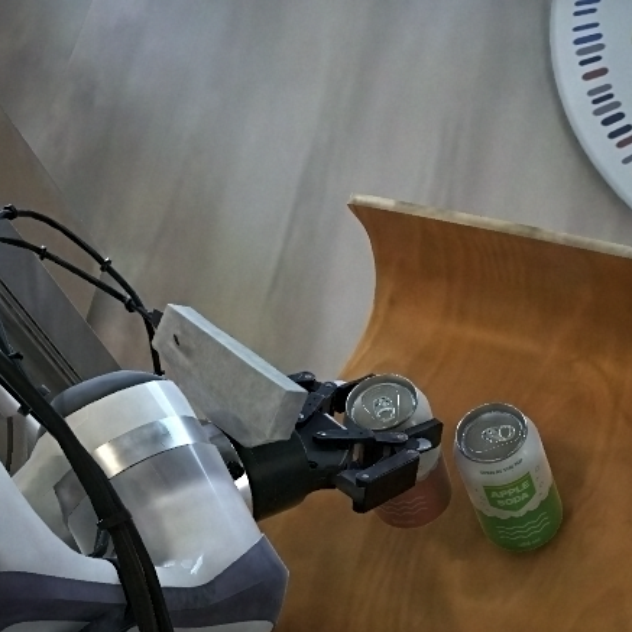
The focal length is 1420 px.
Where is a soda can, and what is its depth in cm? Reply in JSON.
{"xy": [508, 469], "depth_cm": 103.4}
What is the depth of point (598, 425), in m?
1.17
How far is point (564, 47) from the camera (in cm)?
226.9
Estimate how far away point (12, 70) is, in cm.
269.6
